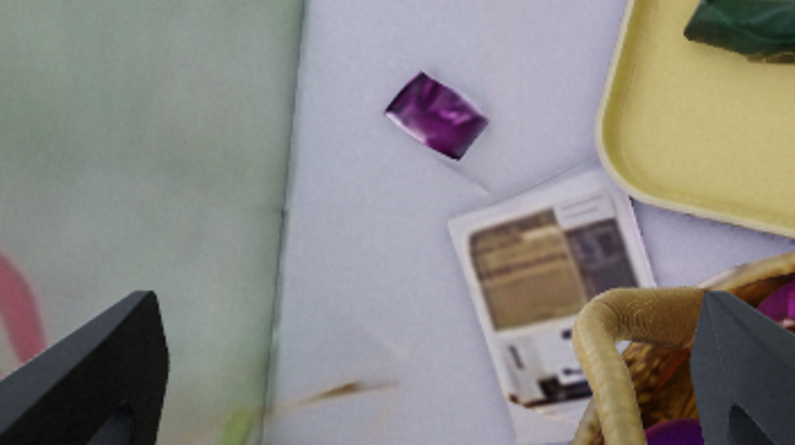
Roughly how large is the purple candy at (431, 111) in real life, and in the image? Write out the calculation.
Actual size ≈ 5.5 cm
Edges: (402, 88), (472, 144)
Size in pixels = sqrt((472 - 402)^2 + (144 - 88)^2) = 90 px
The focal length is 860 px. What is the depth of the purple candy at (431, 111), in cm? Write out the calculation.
Distance from the camera = focal length * actual size / size in pixels = 860 * 5.5 / 90 = 52.6 cm
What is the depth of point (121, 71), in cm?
39.7
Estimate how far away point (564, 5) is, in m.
0.49
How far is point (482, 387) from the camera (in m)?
0.47
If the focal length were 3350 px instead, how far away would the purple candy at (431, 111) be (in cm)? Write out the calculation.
Distance from the camera = focal length * actual size / size in pixels = 3350 * 5.5 / 90 = 204.7 cm
